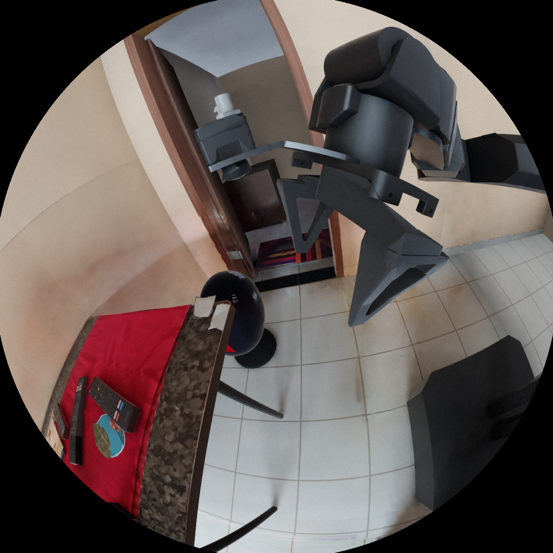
Input: What's the camera depth reading for the black remote at (83, 382), in centimetres? No need to be exact.
Output: 25 centimeters, roughly.
Input: dist the black remote at (83, 382) to the off-white sheet at (207, 302), in centimetres? No need to be exact.
Output: The distance is about 40 centimeters.
Input: At what distance from the camera does the off-white sheet at (207, 302) appear, in centimetres? No need to be exact.
Output: It's 34 centimeters away.
Input: Which is farther from the spot the photo was taken from, pixel (175, 427) or pixel (461, 336)?
Output: Farther: pixel (461, 336)
Input: Looking at this photo, is pixel (130, 112) farther from the camera than pixel (374, 286)?
Output: Yes
Input: Determine whether pixel (334, 467) or pixel (130, 410) is closer to the camera.
Output: Pretty sure it's pixel (130, 410).
Input: what depth is pixel (426, 303) at
Report lengths in centimetres. No need to be exact.
Output: Depth: 92 centimeters.
Input: Kindly provide the distance between pixel (334, 467) and pixel (374, 286). Report lengths in centimetres. No need to be exact.
Output: About 93 centimeters.
